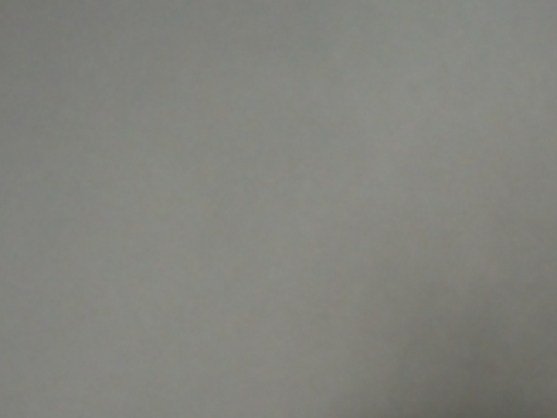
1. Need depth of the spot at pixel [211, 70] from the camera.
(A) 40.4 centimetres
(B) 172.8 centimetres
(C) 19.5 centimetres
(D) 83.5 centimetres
(C) 19.5 centimetres
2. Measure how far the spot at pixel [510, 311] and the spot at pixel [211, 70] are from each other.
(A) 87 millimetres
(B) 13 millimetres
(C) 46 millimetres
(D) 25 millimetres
(A) 87 millimetres
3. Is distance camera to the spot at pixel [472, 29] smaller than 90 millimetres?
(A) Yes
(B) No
(B) No
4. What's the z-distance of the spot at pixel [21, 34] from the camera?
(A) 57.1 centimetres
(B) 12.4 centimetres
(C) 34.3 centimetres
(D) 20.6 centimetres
(D) 20.6 centimetres
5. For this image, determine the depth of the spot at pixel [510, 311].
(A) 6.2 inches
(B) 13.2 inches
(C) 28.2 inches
(A) 6.2 inches
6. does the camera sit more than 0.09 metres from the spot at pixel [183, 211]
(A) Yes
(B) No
(A) Yes
